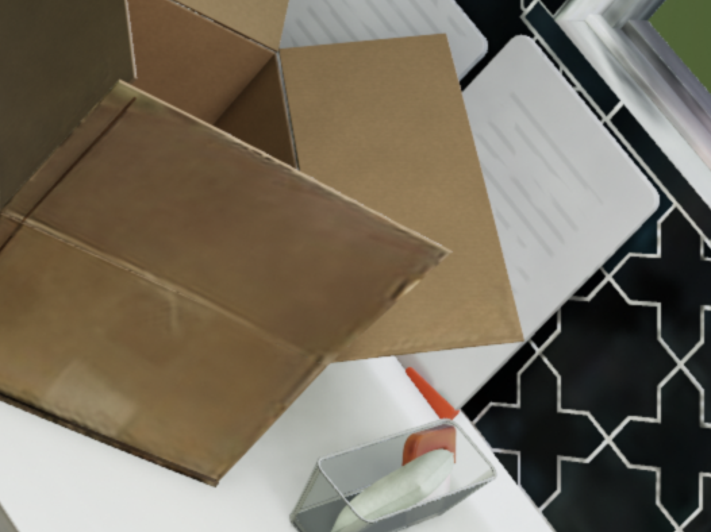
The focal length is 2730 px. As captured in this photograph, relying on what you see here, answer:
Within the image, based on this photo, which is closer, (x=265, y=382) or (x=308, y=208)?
(x=308, y=208)

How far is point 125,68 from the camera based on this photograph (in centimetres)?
201.5

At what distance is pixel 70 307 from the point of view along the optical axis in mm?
2128

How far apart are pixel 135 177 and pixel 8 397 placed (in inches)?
9.89

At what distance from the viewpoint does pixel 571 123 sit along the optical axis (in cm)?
251.0

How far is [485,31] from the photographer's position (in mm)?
2576

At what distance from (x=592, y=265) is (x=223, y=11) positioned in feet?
1.34

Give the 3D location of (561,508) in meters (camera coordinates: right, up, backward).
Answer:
(0.192, -0.226, -2.549)

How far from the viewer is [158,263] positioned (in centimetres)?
210.7

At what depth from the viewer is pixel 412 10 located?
2604 mm

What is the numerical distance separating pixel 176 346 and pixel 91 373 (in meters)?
0.07

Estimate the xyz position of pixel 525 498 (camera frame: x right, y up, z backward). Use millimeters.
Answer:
(159, -219, -2569)

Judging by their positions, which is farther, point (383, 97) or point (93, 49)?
point (383, 97)

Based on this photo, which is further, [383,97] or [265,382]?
[383,97]

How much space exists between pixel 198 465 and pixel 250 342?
14.5cm

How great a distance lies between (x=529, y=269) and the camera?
253.1cm

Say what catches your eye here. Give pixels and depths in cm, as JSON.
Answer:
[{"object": "clear sponge caddy", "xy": [331, 511], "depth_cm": 227.2}]

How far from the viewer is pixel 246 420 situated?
2232 millimetres
